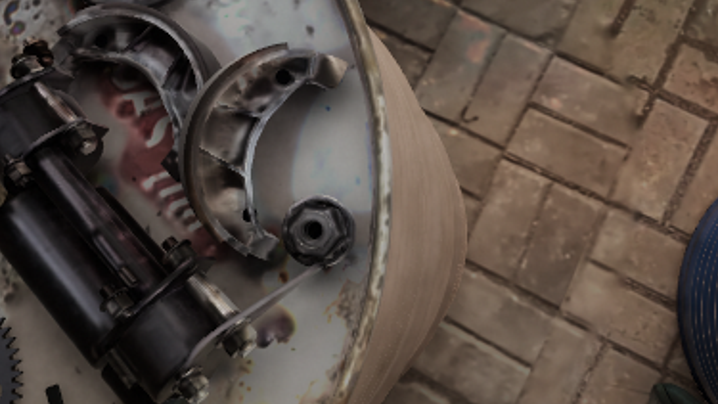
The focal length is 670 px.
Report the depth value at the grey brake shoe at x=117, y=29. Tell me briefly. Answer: Along the camera's viewing axis, the grey brake shoe at x=117, y=29 is 38.1 cm out.
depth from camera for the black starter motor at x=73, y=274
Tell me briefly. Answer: The black starter motor at x=73, y=274 sits 34.6 cm from the camera.
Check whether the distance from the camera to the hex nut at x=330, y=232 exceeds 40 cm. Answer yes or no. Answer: No.
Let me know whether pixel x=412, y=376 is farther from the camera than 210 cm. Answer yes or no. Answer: No.
